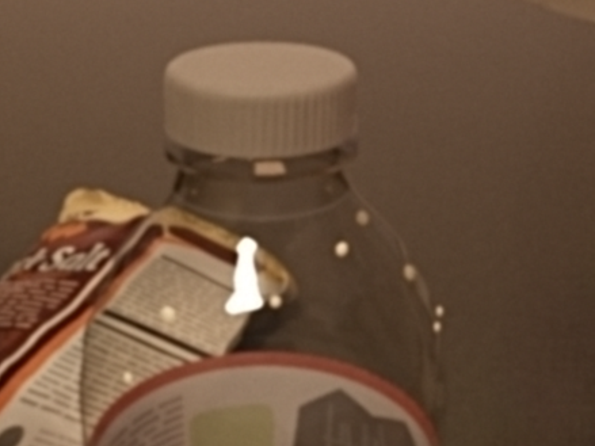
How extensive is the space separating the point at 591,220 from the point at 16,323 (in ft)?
1.376

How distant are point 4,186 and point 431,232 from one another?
1.037 feet

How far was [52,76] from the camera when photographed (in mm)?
1050

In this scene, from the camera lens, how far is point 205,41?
3.894 feet

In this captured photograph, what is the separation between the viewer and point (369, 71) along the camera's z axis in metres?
1.080

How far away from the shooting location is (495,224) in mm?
729

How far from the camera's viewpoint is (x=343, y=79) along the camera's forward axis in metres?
0.154

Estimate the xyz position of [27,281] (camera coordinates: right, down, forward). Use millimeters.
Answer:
(-135, 29, 529)

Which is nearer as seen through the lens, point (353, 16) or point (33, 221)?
point (33, 221)

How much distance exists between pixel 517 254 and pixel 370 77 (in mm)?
412

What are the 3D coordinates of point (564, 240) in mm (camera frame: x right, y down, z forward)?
(176, 12, 706)

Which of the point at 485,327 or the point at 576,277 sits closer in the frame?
the point at 485,327

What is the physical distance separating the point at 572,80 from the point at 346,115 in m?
0.947

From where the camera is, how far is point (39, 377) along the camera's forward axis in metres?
0.456

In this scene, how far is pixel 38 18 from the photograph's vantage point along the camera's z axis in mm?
1284

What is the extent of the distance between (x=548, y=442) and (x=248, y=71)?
38.4cm

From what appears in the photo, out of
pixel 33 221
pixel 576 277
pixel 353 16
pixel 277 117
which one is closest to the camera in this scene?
pixel 277 117

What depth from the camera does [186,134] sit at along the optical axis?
15.4 cm

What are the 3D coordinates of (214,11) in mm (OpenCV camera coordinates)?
(-104, -266, 1327)

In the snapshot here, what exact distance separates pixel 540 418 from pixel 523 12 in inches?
35.82

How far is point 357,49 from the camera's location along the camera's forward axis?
1.160 m

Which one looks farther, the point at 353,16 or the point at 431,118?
the point at 353,16

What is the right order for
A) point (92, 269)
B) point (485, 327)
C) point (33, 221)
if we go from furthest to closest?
point (33, 221), point (485, 327), point (92, 269)
